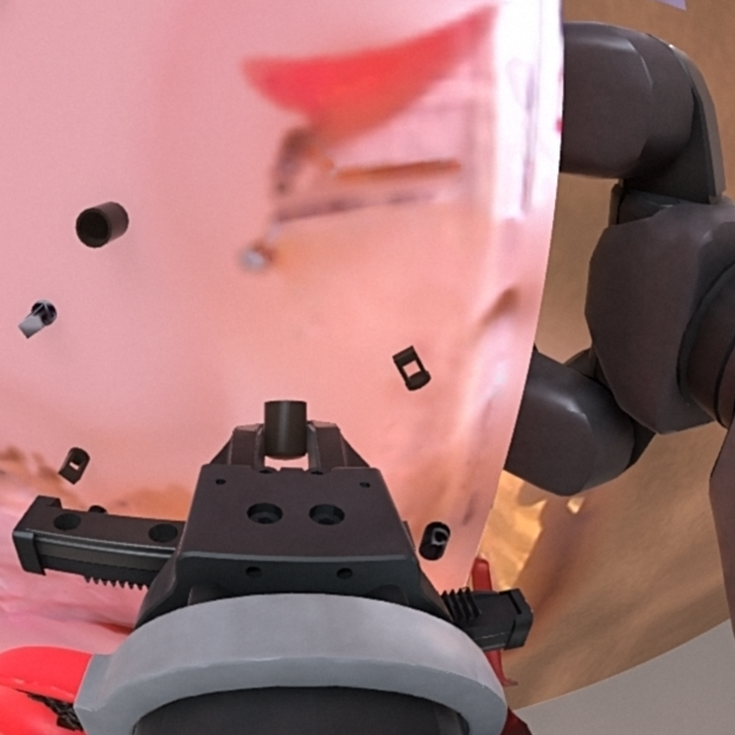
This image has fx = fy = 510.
the point at (518, 458) to the point at (345, 541) depth separation: 29.4 centimeters.
the point at (132, 519) → the dark hollow cylinder @ (282, 417) length: 7.8 centimeters.
the point at (388, 615) distance from the point at (89, 557): 5.9 centimeters.
greater camera distance (the point at (677, 244), the dark hollow cylinder @ (282, 417)): The point at (677, 244).
the point at (132, 519) depth from viewpoint: 9.2 centimeters.
lens-to-point at (272, 435) distance: 16.5 centimeters.
farther object (the point at (388, 615) | the point at (89, 557)): The point at (89, 557).
